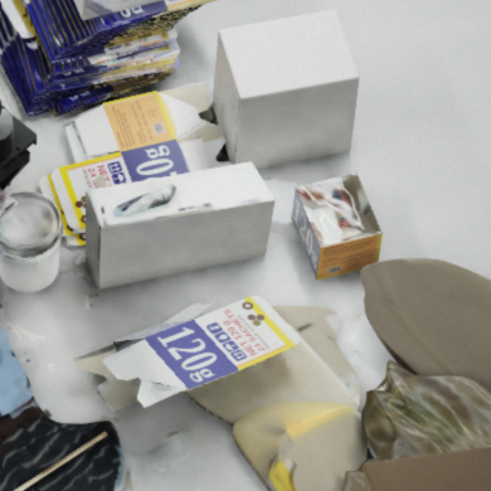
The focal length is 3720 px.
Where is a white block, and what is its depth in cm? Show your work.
Location: (271, 71)
Edge pixels: (273, 20), (298, 161)
Size in the image = √((298 − 273)² + (161 − 20)²) = 143 px
Physical size ≈ 18.3 cm
Distance from the camera = focal length × physical size ÷ size in the image = 3720 × 18.3 ÷ 143 = 476.1 cm
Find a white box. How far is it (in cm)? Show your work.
Location: (170, 236)
Edge pixels: (85, 241), (274, 203)
Size in the image = √((274 − 85)² + (241 − 203)²) = 193 px
Physical size ≈ 23.1 cm
Distance from the camera = focal length × physical size ÷ size in the image = 3720 × 23.1 ÷ 193 = 445.2 cm
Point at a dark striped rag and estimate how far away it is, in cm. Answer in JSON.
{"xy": [38, 438], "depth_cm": 435.9}
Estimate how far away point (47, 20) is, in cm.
460.9
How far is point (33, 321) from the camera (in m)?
4.459
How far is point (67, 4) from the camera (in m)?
4.601
